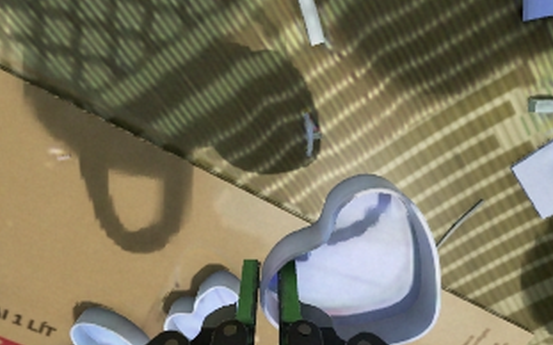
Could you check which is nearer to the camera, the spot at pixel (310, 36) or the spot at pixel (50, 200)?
spot at pixel (310, 36)
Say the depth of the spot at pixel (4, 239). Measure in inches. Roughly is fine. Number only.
10
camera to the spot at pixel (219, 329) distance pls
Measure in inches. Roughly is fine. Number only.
4
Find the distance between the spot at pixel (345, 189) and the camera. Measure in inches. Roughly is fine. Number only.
5
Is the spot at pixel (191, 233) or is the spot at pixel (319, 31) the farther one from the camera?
spot at pixel (191, 233)
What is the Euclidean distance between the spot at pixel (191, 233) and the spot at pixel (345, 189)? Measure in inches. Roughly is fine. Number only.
7
